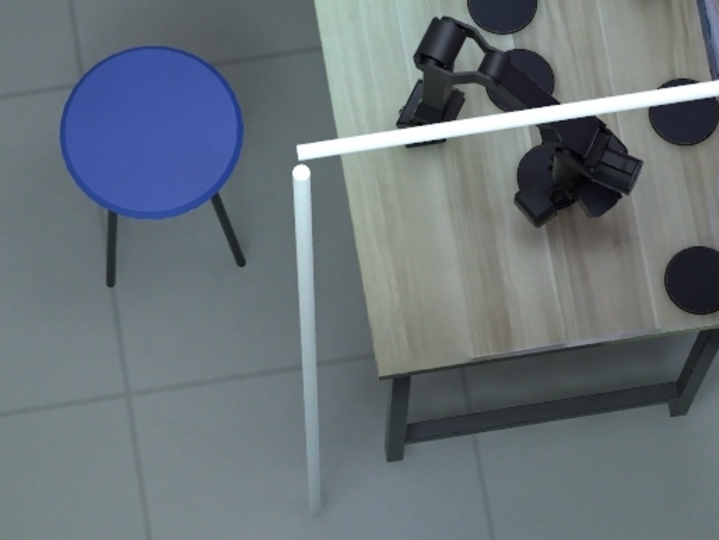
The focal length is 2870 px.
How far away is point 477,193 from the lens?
176.86 inches

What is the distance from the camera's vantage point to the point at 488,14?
4570 mm

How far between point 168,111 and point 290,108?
0.52 meters

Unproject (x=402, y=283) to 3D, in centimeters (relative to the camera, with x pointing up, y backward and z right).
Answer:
(-2.1, -445.1, 6.6)

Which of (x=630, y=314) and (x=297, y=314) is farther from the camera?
(x=297, y=314)

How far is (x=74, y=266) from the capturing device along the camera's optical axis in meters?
5.23

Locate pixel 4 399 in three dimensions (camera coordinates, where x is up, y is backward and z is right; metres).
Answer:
(-0.232, -5.155, -0.637)

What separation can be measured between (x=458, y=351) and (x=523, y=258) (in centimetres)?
18.3

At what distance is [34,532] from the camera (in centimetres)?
508.7

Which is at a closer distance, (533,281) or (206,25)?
(533,281)

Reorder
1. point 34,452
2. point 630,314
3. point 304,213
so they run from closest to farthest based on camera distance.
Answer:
point 304,213 → point 630,314 → point 34,452

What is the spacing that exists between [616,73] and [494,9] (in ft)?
0.72

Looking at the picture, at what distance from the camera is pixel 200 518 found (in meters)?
5.10

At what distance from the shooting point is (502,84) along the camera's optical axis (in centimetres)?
413.7

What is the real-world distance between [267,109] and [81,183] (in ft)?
2.00

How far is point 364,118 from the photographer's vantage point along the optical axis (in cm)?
452.8

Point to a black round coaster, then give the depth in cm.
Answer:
[497,2], 457.6 cm

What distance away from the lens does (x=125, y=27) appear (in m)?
5.36
